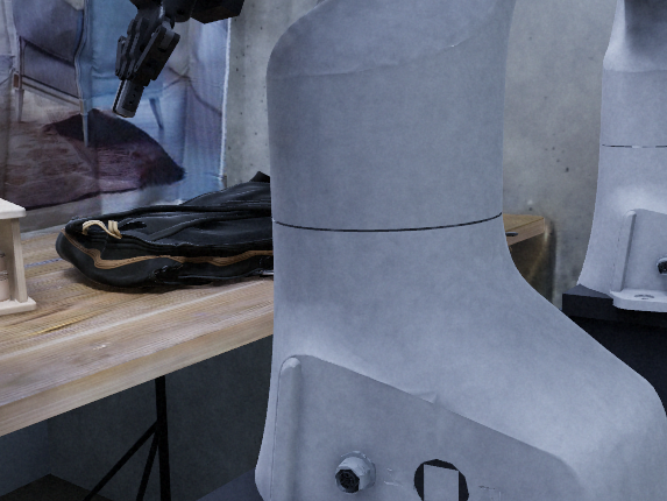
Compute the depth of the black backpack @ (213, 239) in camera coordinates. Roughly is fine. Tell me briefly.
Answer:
The estimated depth of the black backpack @ (213, 239) from the camera is 95 centimeters.
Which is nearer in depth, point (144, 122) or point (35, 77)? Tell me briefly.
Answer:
Of point (35, 77) and point (144, 122), the one nearer the lens is point (35, 77).
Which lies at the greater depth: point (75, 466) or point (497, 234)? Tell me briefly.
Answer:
Looking at point (75, 466) and point (497, 234), the one further back is point (75, 466).
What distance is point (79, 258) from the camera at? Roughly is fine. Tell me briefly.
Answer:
The depth of point (79, 258) is 97 centimeters.
